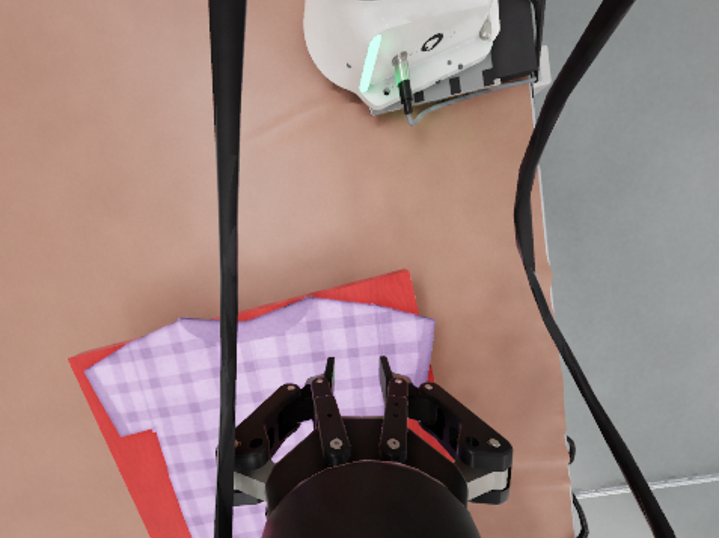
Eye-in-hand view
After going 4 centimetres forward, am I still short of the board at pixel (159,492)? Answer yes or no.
yes
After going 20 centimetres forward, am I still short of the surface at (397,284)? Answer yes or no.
no
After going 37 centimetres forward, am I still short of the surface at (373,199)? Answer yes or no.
no
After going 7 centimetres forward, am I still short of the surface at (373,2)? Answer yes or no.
no
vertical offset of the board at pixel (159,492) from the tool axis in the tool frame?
down 0.228 metres
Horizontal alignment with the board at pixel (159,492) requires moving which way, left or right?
left
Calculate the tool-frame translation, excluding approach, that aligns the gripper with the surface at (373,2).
right 0.013 metres and up 0.300 metres
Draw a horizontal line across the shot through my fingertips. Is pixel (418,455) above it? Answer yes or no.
no
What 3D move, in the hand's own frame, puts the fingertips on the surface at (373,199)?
right 0.027 metres, up 0.162 metres and forward 0.153 metres
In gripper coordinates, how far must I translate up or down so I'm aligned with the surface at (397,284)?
up 0.057 metres
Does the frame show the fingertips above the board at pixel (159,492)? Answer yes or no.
yes
